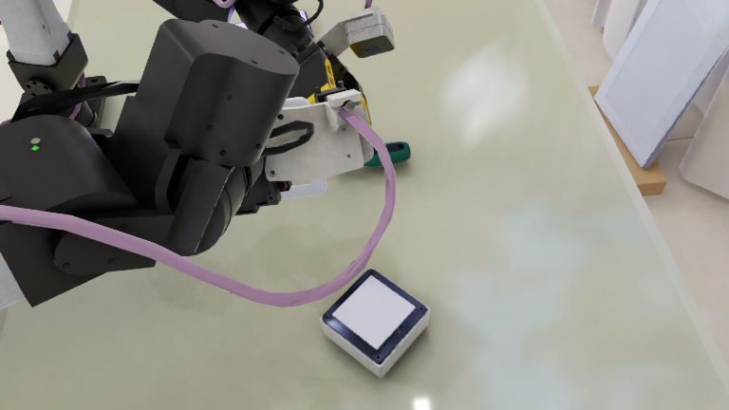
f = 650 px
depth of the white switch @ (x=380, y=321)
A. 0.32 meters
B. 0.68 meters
B
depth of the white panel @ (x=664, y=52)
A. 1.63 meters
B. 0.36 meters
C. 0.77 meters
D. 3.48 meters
A
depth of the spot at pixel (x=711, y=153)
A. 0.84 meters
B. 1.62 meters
B
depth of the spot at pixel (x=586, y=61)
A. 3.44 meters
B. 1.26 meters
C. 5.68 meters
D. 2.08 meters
D
